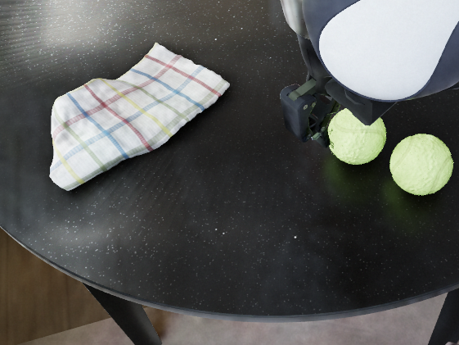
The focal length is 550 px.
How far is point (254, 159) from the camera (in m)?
0.673
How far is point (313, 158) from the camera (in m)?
0.669
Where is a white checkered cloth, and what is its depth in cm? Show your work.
Position in the image: (173, 89)
Edge pixels: (54, 152), (205, 68)
Span in the image = sqrt((205 - 54)^2 + (152 - 68)^2) = 173 px
Real span ≈ 22.7 cm
Depth = focal length * real span / span in the image = 550 * 22.7 / 173 = 72.2 cm
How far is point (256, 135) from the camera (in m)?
0.694
